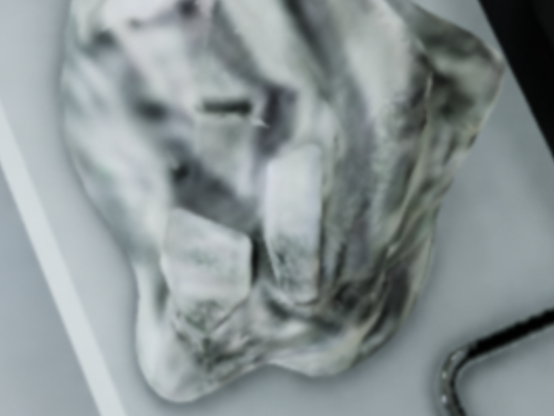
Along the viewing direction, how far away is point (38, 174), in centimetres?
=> 69.7
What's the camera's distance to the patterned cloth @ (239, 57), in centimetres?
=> 64.4
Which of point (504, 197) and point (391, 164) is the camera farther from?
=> point (504, 197)
